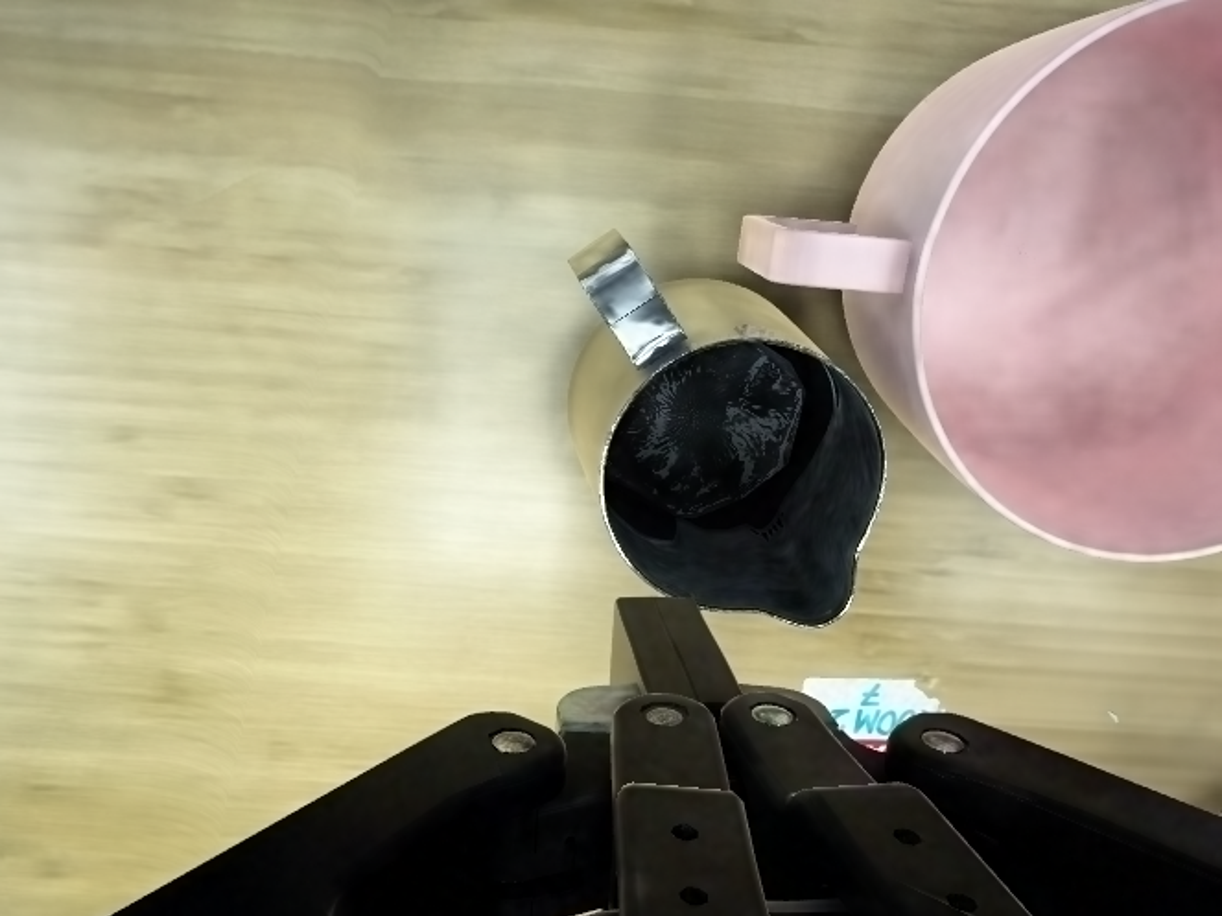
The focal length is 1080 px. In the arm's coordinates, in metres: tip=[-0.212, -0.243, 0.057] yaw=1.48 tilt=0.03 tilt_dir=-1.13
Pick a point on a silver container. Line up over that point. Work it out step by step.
Silver container: pixel (697, 369)
Going straight down, the gripper lands at: (602, 487)
Gap right in the image ≈ 0.034 m
Gap up in the image ≈ 0.014 m
Image right, in the arm's axes = (cos(yaw), sin(yaw)) = (cos(1.48), sin(1.48)) = (0.091, 0.996)
Image up, in the arm's axes = (-sin(yaw), cos(yaw)) = (-0.996, 0.091)
Move = gap right · image right + gap up · image up = 0.034 · (0.091, 0.996) + 0.014 · (-0.996, 0.091) = (-0.011, 0.035) m
Target = tip + move = (-0.212, -0.243) + (-0.011, 0.035) = (-0.223, -0.208) m
Distance to move = √((-0.011)² + 0.035²) = 0.037 m
Lined up before moving (within 0.02 m)? 0.037 ≥ 0.02, so no
